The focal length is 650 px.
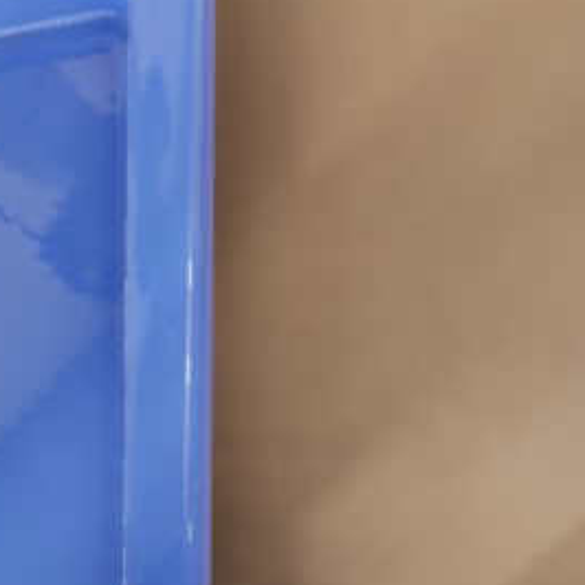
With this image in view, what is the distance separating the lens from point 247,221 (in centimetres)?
13.6

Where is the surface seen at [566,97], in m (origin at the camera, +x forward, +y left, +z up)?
(0.129, -0.046, 0.032)

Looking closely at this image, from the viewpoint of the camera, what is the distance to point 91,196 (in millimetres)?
142

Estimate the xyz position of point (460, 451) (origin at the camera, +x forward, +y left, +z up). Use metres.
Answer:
(0.120, -0.030, -0.030)

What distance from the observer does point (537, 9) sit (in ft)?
0.435

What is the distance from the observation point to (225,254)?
5.35 inches

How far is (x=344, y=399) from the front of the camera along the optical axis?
4.95 inches

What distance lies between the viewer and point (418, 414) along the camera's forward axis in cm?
12.3

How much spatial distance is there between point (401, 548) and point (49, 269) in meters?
0.094

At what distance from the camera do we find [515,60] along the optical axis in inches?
5.18

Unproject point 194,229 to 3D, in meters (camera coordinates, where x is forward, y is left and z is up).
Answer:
(0.104, 0.016, 0.009)

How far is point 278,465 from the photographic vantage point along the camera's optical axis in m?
0.126

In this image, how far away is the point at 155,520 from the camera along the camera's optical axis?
0.096 m
